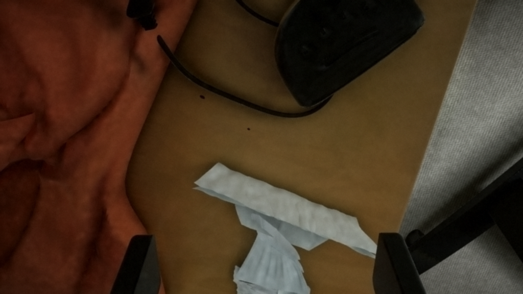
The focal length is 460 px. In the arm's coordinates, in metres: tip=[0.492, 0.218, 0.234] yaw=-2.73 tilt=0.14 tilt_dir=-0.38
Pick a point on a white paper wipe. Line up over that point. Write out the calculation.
White paper wipe: at (253, 206)
Where the gripper would land: (290, 85)
Offset right in the picture ≈ -0.023 m
Offset up in the picture ≈ -0.084 m
Picture right, in the arm's axes = (cos(yaw), sin(yaw)) = (cos(-2.73), sin(-2.73)) = (-0.916, -0.400)
Picture up, in the arm's axes = (-sin(yaw), cos(yaw)) = (0.400, -0.916)
Move = offset right * picture right + offset up * picture up = -0.023 * (-0.916, -0.400) + (-0.084) * (0.400, -0.916) = (-0.013, 0.086) m
Target = tip + move = (0.492, 0.218) + (-0.013, 0.086) = (0.479, 0.304) m
Distance to move = sqrt((-0.013)^2 + 0.086^2) = 0.087 m
Lined up before the move (within 0.02 m)? 0.087 >= 0.02, so no
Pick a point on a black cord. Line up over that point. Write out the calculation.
Black cord: at (180, 67)
Where the gripper would land: (290, 85)
Offset right in the picture ≈ -0.079 m
Offset up in the picture ≈ 0.013 m
Picture right, in the arm's axes = (cos(yaw), sin(yaw)) = (cos(-2.73), sin(-2.73)) = (-0.916, -0.400)
Picture up, in the arm's axes = (-sin(yaw), cos(yaw)) = (0.400, -0.916)
Move = offset right * picture right + offset up * picture up = -0.079 * (-0.916, -0.400) + 0.013 * (0.400, -0.916) = (0.078, 0.020) m
Target = tip + move = (0.492, 0.218) + (0.078, 0.020) = (0.570, 0.238) m
Distance to move = sqrt(0.078^2 + 0.020^2) = 0.081 m
Lined up before the move (within 0.02 m)? 0.081 >= 0.02, so no
